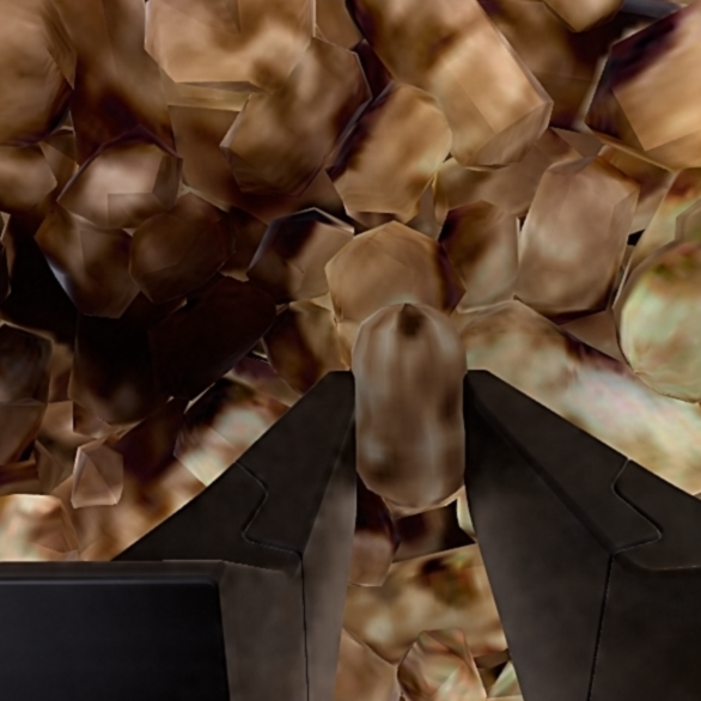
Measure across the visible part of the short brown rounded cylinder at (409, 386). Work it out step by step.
Real size: about 3.0 cm
Edge pixels: (409, 302), (409, 508)
Size in the image = 508 - 302 = 206 px
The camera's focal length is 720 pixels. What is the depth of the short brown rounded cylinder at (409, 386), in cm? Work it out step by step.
Depth = focal length * real size / size in the image = 720 * 3.0 / 206 = 10.5 cm
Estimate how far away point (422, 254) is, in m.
0.129
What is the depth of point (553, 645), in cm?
7.3
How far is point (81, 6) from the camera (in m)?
0.125
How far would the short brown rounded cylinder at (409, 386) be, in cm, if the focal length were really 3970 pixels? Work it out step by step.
Depth = focal length * real size / size in the image = 3970 * 3.0 / 206 = 57.8 cm
